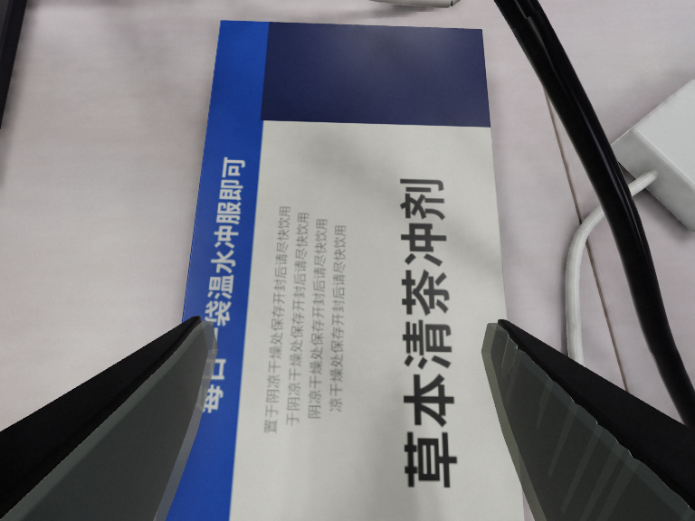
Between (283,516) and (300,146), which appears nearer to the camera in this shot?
(283,516)

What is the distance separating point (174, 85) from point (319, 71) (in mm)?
67

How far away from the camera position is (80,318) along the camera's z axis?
129 mm

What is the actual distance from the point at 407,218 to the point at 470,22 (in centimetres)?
11.0

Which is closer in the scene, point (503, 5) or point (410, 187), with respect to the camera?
point (503, 5)

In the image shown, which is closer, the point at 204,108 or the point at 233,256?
the point at 233,256

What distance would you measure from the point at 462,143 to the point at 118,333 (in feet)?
0.448

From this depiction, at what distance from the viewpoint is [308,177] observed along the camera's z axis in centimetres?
12.0

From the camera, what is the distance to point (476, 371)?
0.107 metres

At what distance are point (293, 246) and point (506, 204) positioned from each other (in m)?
0.086

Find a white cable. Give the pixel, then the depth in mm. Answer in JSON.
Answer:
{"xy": [577, 353], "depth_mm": 125}

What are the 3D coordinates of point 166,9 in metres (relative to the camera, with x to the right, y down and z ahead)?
(-0.081, -0.111, 0.162)

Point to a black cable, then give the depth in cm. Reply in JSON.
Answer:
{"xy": [646, 290], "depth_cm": 9.0}

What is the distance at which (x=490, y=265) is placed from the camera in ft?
0.375

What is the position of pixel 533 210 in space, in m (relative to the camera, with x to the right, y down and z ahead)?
(0.073, -0.020, 0.142)

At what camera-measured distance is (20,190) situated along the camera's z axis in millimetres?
140

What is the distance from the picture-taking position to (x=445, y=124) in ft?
0.414

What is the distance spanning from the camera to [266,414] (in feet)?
0.336

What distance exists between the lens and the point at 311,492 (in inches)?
3.86
